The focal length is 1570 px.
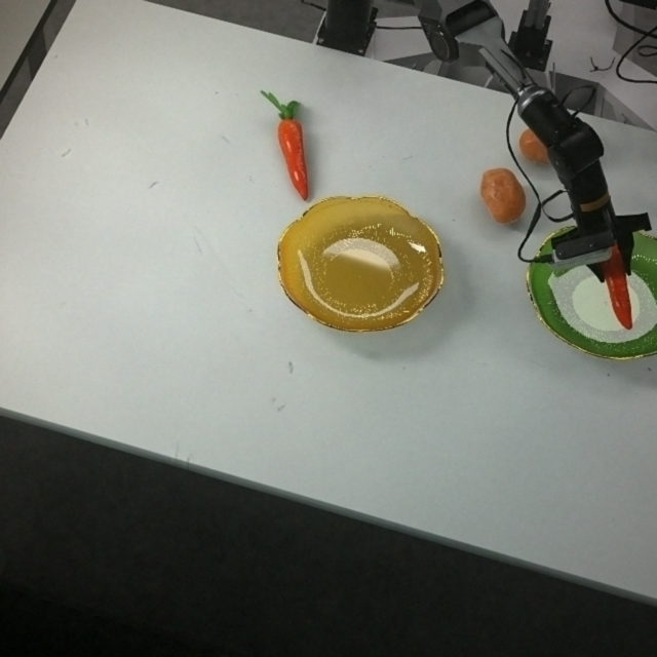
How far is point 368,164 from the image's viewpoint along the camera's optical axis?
246.2 centimetres

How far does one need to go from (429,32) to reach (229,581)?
3.672 ft

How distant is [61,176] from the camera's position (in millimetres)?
2421

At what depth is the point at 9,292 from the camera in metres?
2.300

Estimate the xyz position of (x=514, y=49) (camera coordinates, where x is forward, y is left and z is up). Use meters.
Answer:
(2.603, -0.309, 0.462)

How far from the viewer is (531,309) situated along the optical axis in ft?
7.637

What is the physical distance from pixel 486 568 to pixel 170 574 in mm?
582

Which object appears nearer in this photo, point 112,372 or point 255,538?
point 112,372

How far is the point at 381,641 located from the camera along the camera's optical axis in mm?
2828

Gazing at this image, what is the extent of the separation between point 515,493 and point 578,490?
0.088 m

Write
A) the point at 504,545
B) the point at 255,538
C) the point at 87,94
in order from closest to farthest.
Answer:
1. the point at 504,545
2. the point at 87,94
3. the point at 255,538

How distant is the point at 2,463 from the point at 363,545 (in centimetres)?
70.3

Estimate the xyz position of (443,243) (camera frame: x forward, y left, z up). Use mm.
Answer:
(2386, -175, 129)

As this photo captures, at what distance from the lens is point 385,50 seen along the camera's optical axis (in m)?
2.624

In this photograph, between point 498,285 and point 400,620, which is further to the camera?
point 400,620

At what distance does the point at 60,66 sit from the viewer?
8.342 ft

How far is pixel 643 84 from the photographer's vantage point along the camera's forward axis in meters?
2.655
